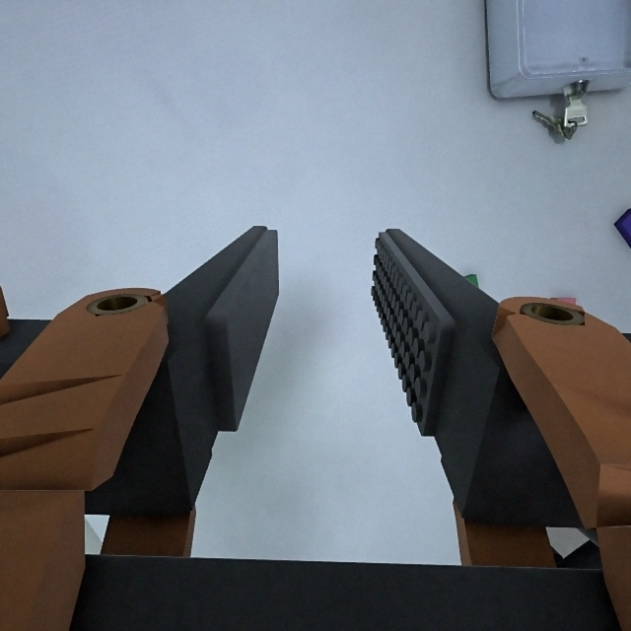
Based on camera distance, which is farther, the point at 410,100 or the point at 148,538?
the point at 410,100

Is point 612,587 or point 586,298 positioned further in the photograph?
point 586,298

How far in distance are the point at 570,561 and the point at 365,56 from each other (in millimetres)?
937

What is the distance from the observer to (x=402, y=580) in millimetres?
19

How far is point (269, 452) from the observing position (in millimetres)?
296

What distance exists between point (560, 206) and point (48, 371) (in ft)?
1.214

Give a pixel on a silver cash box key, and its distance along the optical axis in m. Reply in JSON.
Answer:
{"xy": [579, 111], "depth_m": 0.279}

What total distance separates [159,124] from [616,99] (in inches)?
14.07

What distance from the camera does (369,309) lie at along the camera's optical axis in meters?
0.293

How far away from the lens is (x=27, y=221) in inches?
9.61

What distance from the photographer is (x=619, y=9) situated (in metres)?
0.289

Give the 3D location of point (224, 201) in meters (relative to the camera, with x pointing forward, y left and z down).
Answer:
(0.263, 0.065, -0.081)

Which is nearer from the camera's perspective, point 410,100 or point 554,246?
point 410,100

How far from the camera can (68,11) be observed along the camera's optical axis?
231 mm

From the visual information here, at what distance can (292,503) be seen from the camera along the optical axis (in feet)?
1.002

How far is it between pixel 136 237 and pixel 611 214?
1.255 feet

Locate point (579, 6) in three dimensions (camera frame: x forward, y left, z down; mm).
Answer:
(283, -201, -236)

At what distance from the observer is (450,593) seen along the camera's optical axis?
0.019 meters
